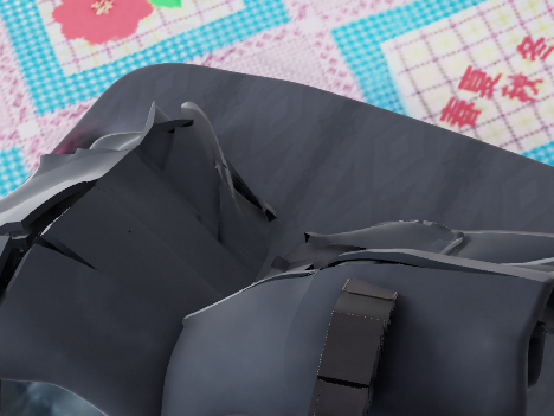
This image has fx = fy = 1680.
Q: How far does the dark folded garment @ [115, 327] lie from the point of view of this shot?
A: About 88.5 cm
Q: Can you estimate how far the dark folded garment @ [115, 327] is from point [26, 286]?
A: About 5.1 cm
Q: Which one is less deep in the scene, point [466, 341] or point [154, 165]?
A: Point [466, 341]
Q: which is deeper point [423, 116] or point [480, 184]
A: Point [423, 116]
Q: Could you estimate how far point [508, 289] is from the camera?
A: About 80.6 cm
